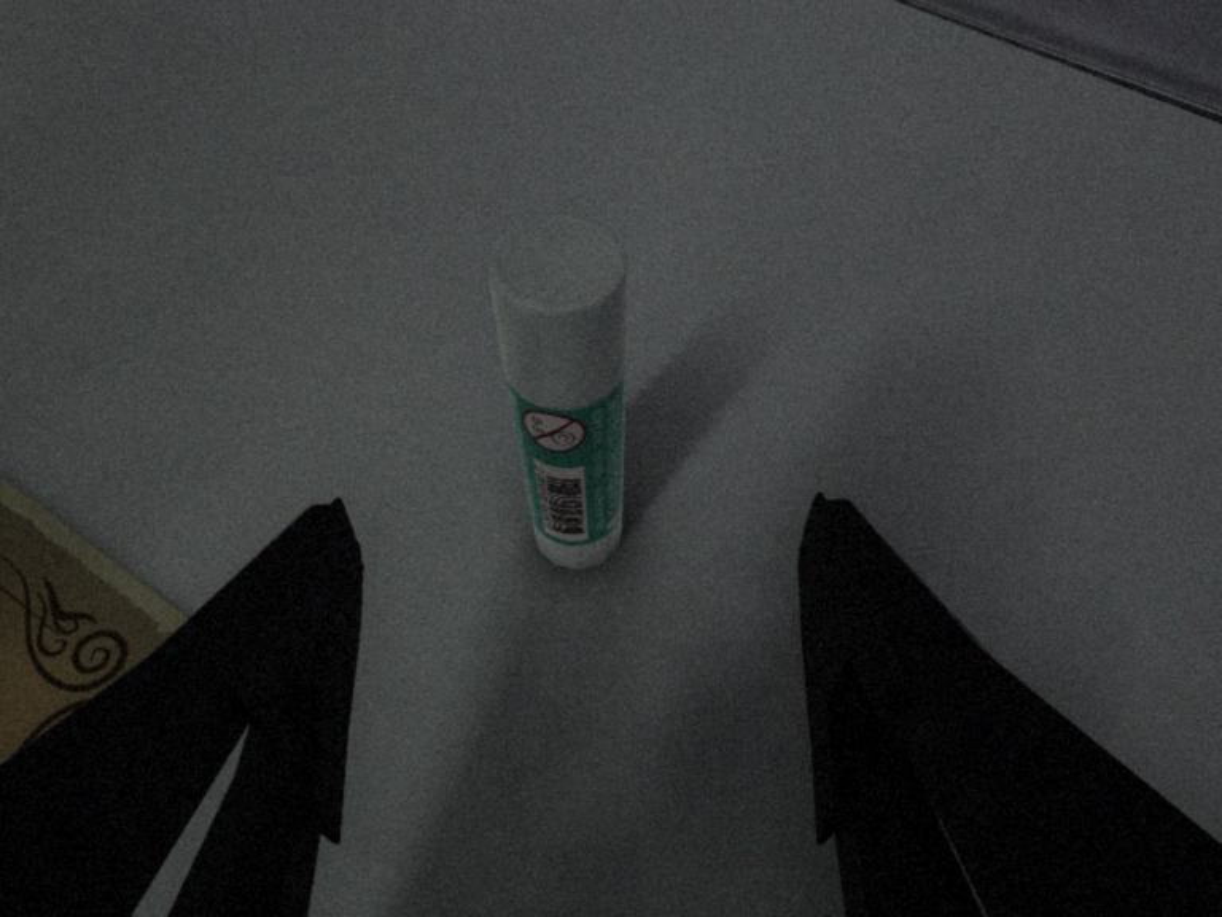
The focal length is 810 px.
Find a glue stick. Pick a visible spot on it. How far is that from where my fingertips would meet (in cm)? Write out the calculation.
Where the fingertips would meet: pixel (579, 535), depth ≈ 10.9 cm
Glue stick: pixel (567, 347), depth ≈ 11.0 cm
Ahead = object depth - fingertip depth = 11.0 - 10.9 = 0.1 cm
Right of the fingertips ≈ -0.2 cm
Down from the fingertips ≈ -2.6 cm
Straight-line distance = sqrt(ahead^2 + right^2 + down^2) = sqrt(0.1^2 + (-0.2)^2 + (-2.6)^2) = 2.6 cm
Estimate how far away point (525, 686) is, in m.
0.160
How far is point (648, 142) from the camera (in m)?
0.249
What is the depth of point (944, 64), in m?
0.270
